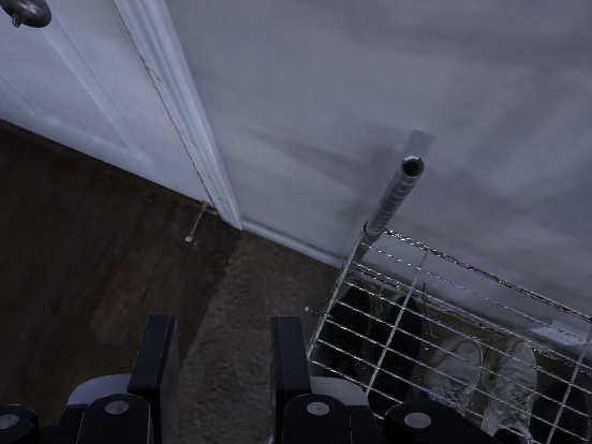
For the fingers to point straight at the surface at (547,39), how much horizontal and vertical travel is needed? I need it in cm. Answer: 19.5 cm to the right, then 6.4 cm up
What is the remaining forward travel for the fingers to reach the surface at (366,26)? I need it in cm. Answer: 35.6 cm
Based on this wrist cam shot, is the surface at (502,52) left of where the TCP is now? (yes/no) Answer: no
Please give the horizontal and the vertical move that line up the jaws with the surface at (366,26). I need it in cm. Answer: 9.3 cm to the right, then 7.0 cm up
